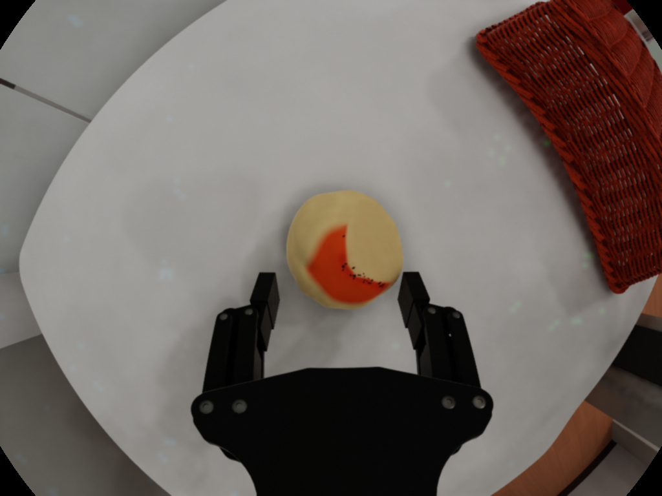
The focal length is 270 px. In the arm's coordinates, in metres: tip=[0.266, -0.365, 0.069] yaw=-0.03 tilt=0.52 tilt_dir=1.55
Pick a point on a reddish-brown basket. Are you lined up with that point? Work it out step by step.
Reddish-brown basket: at (570, 149)
Where the gripper would land: (337, 279)
Error right in the image ≈ 0.170 m
Error up in the image ≈ 0.092 m
Image right, in the arm's axes = (cos(yaw), sin(yaw)) = (cos(-0.03), sin(-0.03)) = (1.000, -0.030)
Image up, in the arm's axes = (-sin(yaw), cos(yaw)) = (0.030, 1.000)
Move = error right × image right + error up × image up = 0.170 × (1.000, -0.030) + 0.092 × (0.030, 1.000) = (0.173, 0.087) m
Target = tip + move = (0.266, -0.365) + (0.173, 0.087) = (0.439, -0.278) m
Distance to move = √(0.173² + 0.087²) = 0.194 m
Lined up (within 0.02 m)? 0.194 ≥ 0.02, so no
